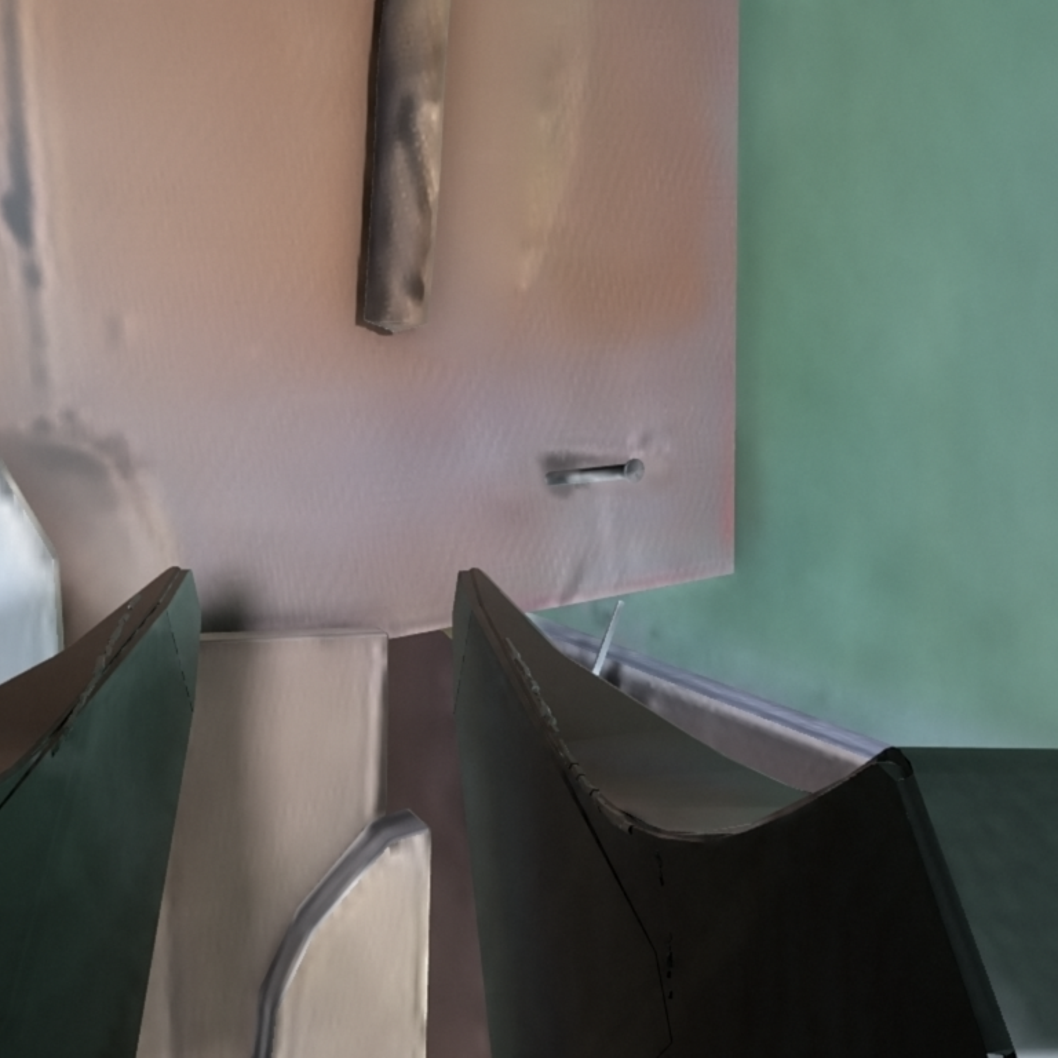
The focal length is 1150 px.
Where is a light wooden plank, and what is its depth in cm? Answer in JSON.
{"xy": [343, 985], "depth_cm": 25.4}
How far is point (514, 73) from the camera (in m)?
0.258
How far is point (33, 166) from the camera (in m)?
0.222
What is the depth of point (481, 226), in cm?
26.1
